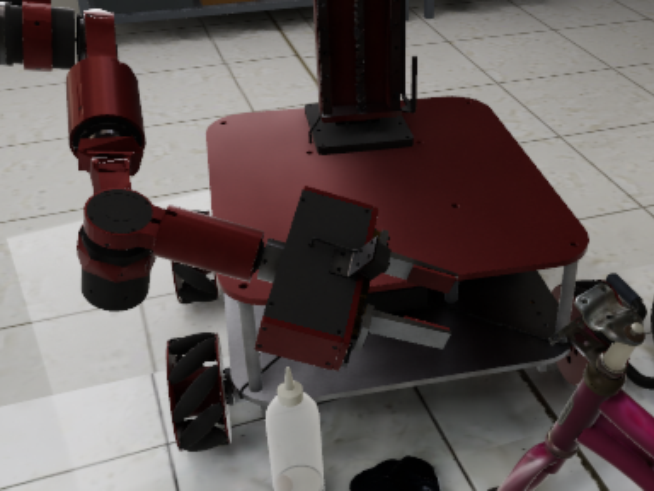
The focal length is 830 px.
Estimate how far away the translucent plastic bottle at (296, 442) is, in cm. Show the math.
Actual span ≈ 7.2 cm
Opposite edges: (268, 444), (321, 441)
Apparent span = √((321 - 268)² + (444 - 441)²) = 53 px
Depth = focal length · actual span / apparent span = 830 · 7.2 / 53 = 112.8 cm
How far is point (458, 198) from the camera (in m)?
1.30
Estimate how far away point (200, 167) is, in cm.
208.3
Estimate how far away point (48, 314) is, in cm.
157.4
